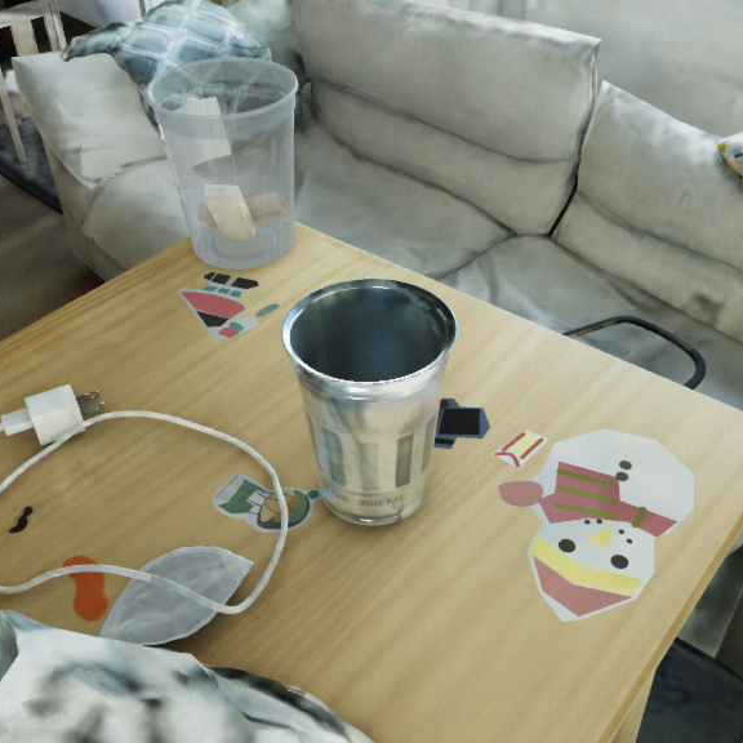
the clear plastic container at (228, 170) grasp width	96 mm.
nearer of the silver metal cup at (378, 334) and the clear plastic container at (228, 170)	The silver metal cup.
the clear plastic container at (228, 170) span	168 mm.
object width the silver metal cup at (378, 334)	77 mm.
the silver metal cup at (378, 334) tip-to-tip length	139 mm.
the white power adapter at (48, 425) depth from viewpoint	566 mm.
